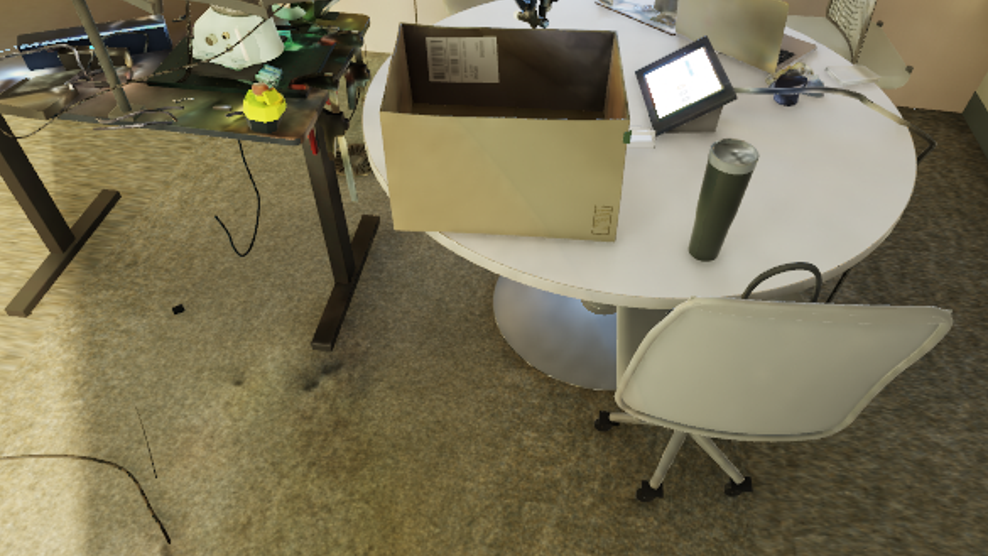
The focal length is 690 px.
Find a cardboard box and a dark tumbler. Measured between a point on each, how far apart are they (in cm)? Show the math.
Cardboard box: pixel (519, 124), depth: about 121.8 cm
Dark tumbler: pixel (730, 179), depth: about 120.8 cm
Gap across the image: about 38.2 cm
Depth gap = 121.8 - 120.8 = 1.0 cm
Straight-line distance = sqrt(gap across the image^2 + depth gap^2) = sqrt(38.2^2 + 1.0^2) = 38.2 cm
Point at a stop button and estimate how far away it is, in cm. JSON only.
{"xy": [271, 103], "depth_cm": 149.5}
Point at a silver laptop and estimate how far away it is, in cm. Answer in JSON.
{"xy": [759, 39], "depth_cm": 180.2}
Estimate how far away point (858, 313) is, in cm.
97.4
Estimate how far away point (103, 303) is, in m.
2.23
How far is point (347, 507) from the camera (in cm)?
178.9
